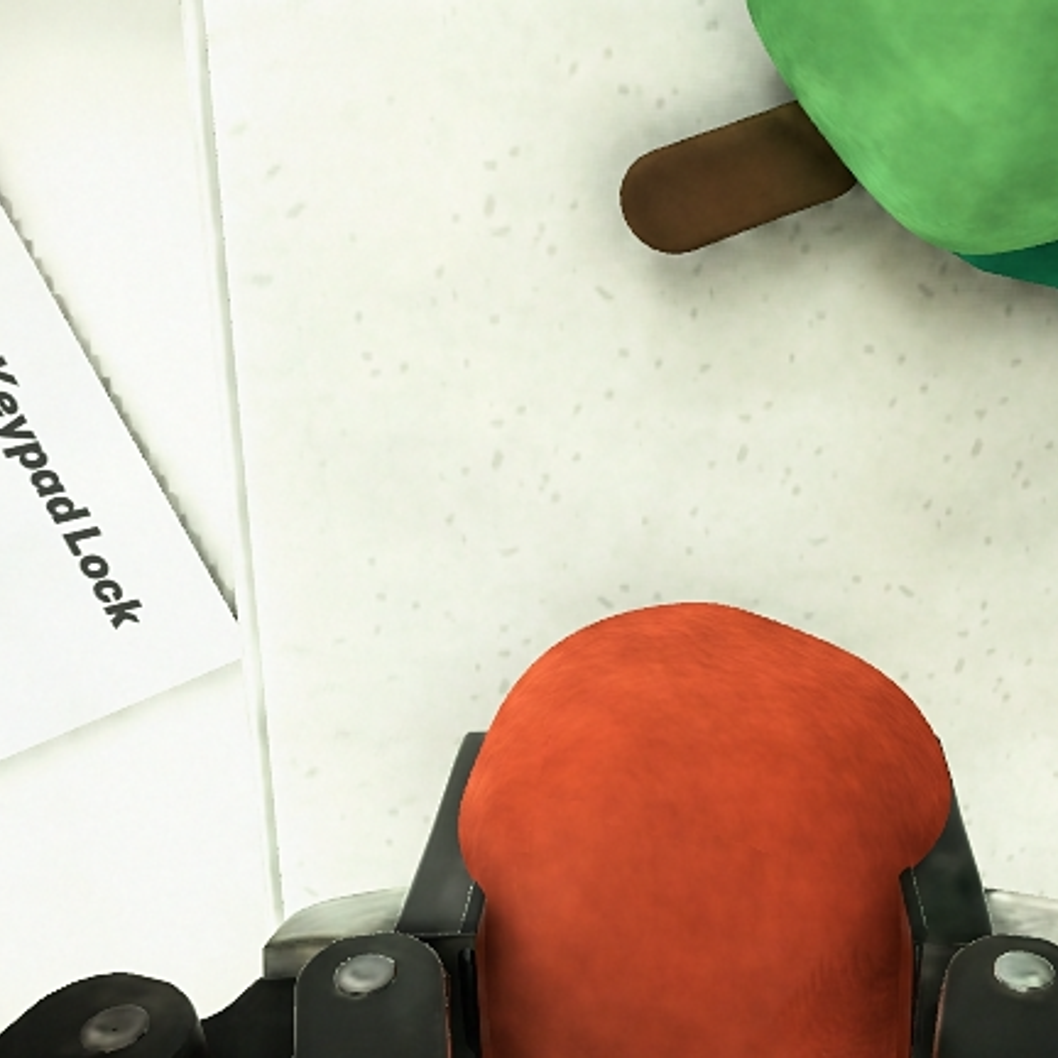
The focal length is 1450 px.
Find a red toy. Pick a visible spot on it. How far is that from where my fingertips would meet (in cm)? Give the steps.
Where the fingertips would meet: at (699, 803), depth ~ 16.4 cm
Red toy: at (701, 851), depth ~ 12.7 cm
Forward = object depth - fingertip depth = 12.7 - 16.4 = -3.7 cm
Right of the fingertips ~ 0.1 cm
Down from the fingertips ~ -0.3 cm
Distance = sqrt(forward**2 + right**2 + down**2) = sqrt((-3.7)**2 + 0.1**2 + (-0.3)**2) = 3.7 cm
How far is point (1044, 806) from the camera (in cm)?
21.6
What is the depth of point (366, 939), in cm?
12.1
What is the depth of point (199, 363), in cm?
33.5
